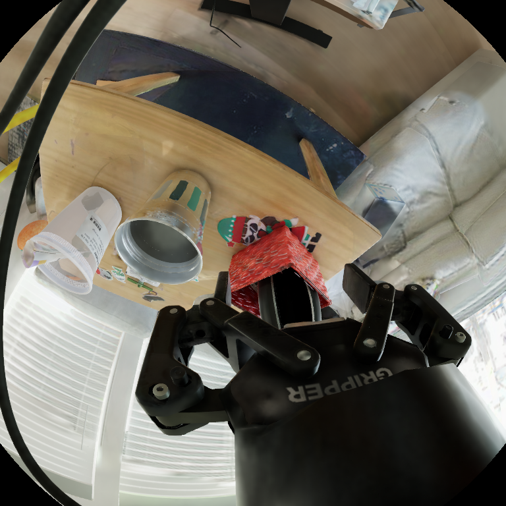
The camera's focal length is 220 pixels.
> How far are the pincers' tips from the translucent plastic tub @ 86,243? (Unit: cm) Just the number.
24.6
> How far are the pincers' tips from point 151,185? (Unit: cm) Just the number.
23.4
> How far are the pincers' tips from point 222,207? (Unit: cm) Just the number.
17.7
